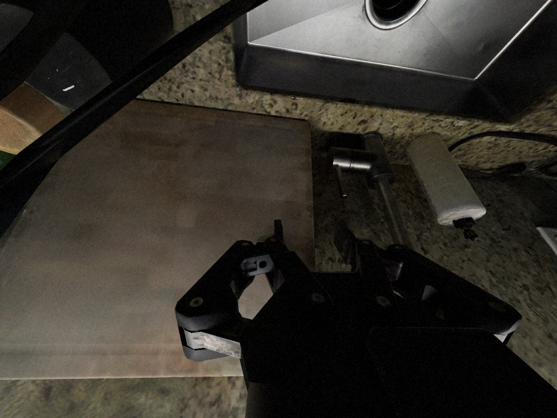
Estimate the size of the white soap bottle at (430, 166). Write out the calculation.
True span ≈ 17.3 cm
Endpoints: (413, 139), (462, 216)
Span in the image = √((462 - 413)² + (216 - 139)²) = 91 px
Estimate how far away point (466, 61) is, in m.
0.39
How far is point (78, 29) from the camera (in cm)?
12.5
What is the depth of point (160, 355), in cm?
19.7
